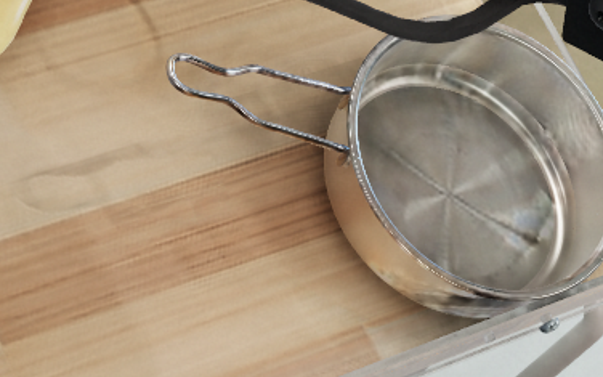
need distance the silver metal pot seen at (481, 214) to the surface at (218, 308)
103 millimetres.
Could you work out the distance between the surface at (353, 207) and the surface at (602, 140)?
89 millimetres.
From this vantage point, how far off is the surface at (149, 324)?
1112 millimetres.
Guess how far the silver metal pot seen at (481, 214) is from the lens.
1183 millimetres.
Find the distance between the surface at (371, 108) and the camera.
1183 millimetres.
how far is the surface at (416, 64) from the surface at (371, 108) in real life
23 millimetres.
Work out how far the surface at (303, 286) is from the camera's viewpoint.
1142 millimetres.
Estimate the camera's range to the surface at (218, 308).
1125 millimetres.
